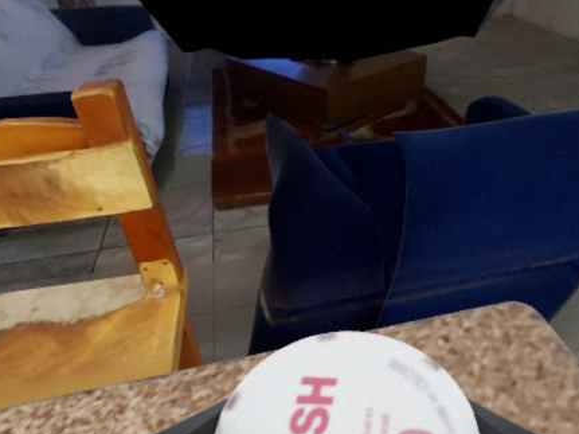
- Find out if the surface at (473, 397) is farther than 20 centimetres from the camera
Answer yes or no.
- yes
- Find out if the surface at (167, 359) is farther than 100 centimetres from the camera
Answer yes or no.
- no
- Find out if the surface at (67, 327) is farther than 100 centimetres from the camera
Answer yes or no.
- no
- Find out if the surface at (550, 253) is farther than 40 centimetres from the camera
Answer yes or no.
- yes
